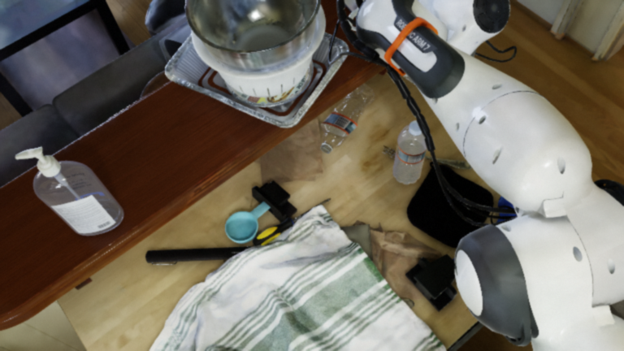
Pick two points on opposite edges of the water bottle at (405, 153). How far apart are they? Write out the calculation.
Real size ≈ 6.2 cm
Edge pixels: (395, 152), (424, 157)
Apparent size = √((424 - 395)² + (157 - 152)²) = 29 px
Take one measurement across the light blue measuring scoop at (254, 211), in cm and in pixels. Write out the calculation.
Real size ≈ 15.8 cm
Edge pixels: (225, 229), (288, 192)
Apparent size = √((288 - 225)² + (229 - 192)²) = 73 px
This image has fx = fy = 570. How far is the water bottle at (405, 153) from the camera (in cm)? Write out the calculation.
Distance = focal length · real size / apparent size = 570 · 6.2 / 29 = 121.9 cm
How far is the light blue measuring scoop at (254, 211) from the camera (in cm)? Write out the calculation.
Distance = focal length · real size / apparent size = 570 · 15.8 / 73 = 123.4 cm
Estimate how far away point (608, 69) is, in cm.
254.7
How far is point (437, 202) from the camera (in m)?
1.252
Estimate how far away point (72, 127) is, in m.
1.988
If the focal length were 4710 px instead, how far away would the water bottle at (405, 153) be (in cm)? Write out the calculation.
Distance = focal length · real size / apparent size = 4710 · 6.2 / 29 = 1007.0 cm
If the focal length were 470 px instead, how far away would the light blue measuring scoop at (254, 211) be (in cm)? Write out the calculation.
Distance = focal length · real size / apparent size = 470 · 15.8 / 73 = 101.7 cm
